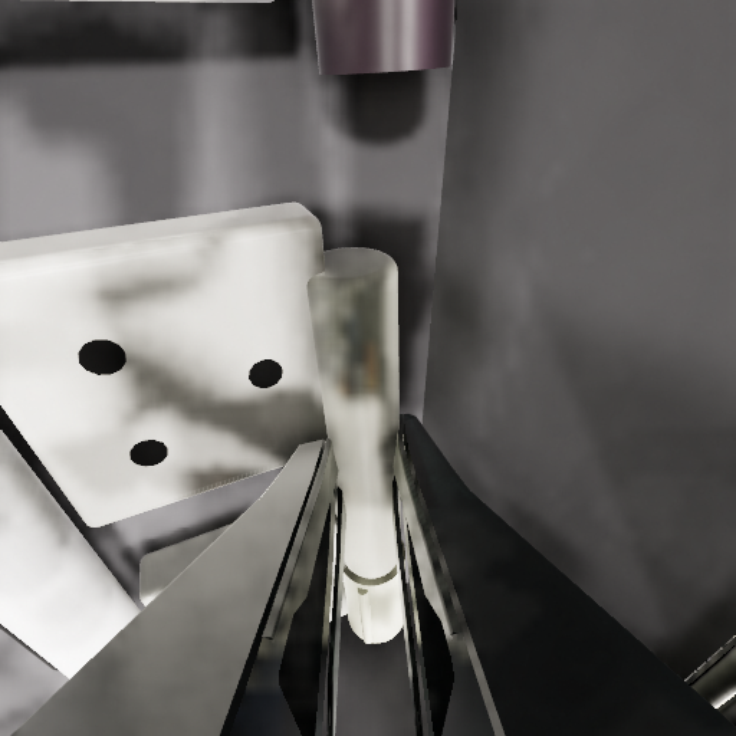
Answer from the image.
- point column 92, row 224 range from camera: 6.2 cm
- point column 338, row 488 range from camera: 9.5 cm
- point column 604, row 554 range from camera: 6.4 cm
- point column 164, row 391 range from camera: 6.7 cm
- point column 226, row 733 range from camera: 3.4 cm
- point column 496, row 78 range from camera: 6.1 cm
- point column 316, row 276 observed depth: 6.6 cm
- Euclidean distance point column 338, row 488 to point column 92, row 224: 6.8 cm
